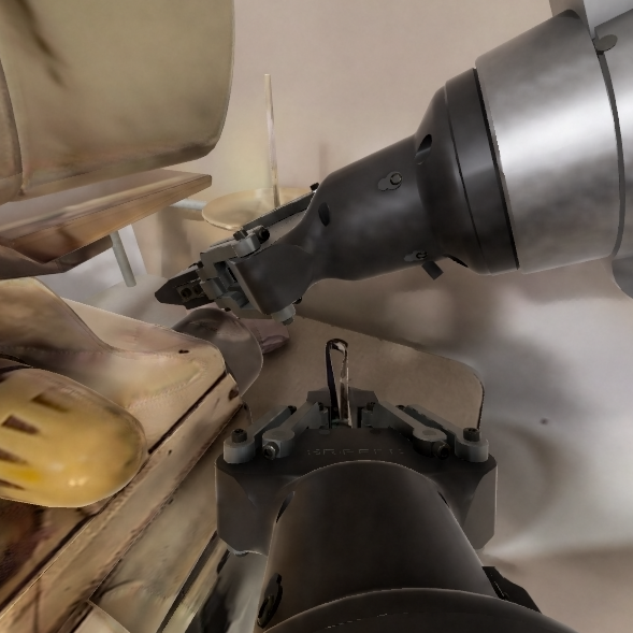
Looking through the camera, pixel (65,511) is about 0.10 meters away.
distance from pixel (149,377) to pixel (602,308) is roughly 0.33 meters
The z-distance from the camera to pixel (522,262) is 0.11 meters.
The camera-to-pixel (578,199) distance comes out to 0.09 meters.
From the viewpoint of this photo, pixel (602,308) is 0.27 meters away.
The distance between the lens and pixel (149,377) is 0.11 meters.
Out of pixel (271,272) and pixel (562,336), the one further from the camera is pixel (562,336).
